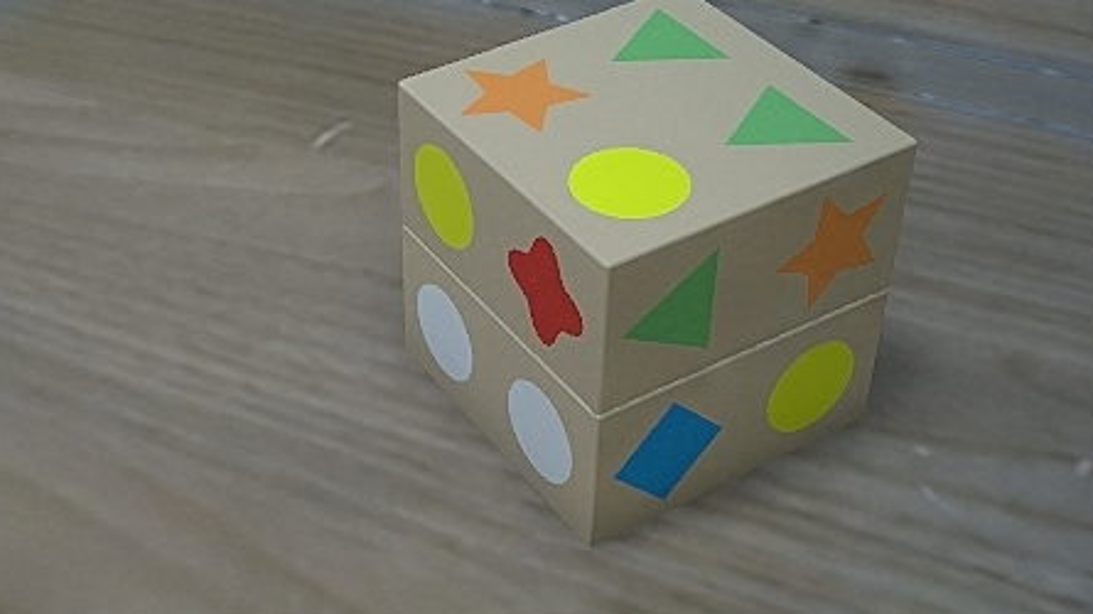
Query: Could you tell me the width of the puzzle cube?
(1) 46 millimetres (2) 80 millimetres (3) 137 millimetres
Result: 2
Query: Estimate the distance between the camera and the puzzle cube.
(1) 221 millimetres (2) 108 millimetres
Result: 1
